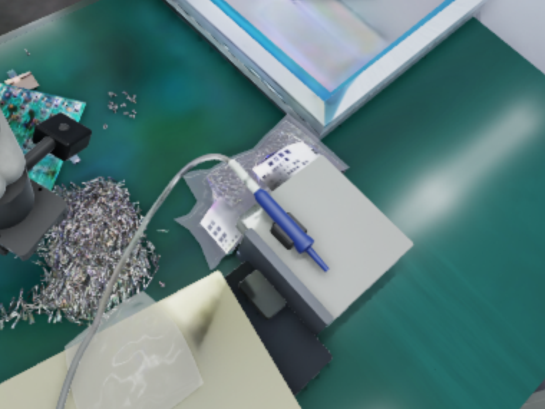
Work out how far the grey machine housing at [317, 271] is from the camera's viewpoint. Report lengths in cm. 63.4
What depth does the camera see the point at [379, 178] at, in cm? 78.1
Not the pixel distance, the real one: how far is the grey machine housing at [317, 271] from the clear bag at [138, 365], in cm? 21.1
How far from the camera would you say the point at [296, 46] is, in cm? 83.0
